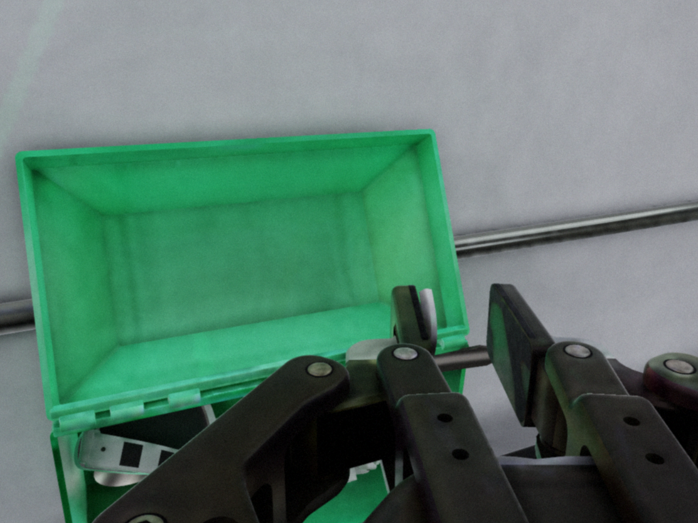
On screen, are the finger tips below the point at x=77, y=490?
no
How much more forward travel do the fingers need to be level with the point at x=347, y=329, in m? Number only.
0.037
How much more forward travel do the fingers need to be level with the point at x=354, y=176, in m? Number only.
0.066
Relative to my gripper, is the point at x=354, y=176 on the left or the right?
left
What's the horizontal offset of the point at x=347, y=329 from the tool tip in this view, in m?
left 0.028
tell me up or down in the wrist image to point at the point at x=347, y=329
down
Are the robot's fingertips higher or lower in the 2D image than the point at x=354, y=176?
lower
